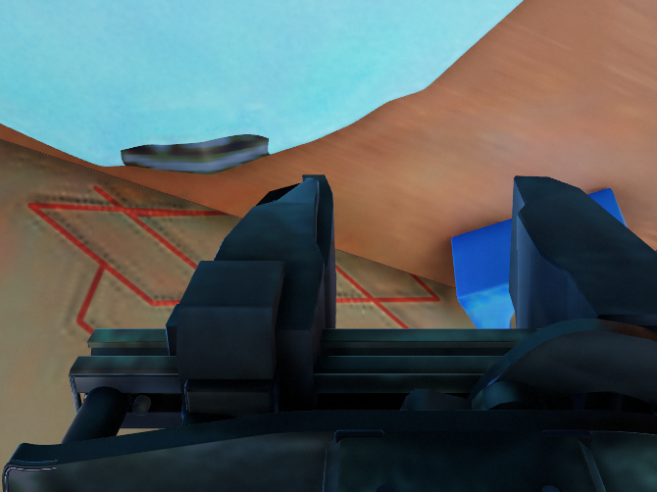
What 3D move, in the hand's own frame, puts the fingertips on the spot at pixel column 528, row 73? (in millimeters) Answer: right by 37; up by 10; forward by 90
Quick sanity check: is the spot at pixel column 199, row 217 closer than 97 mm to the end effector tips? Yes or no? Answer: no
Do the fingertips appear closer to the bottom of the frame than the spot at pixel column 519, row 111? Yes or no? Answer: yes
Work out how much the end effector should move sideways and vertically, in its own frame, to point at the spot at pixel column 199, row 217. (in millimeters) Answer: left by 72; down by 48
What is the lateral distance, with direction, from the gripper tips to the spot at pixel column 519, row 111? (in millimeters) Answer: right by 36
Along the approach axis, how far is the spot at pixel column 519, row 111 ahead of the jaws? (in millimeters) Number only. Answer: 95
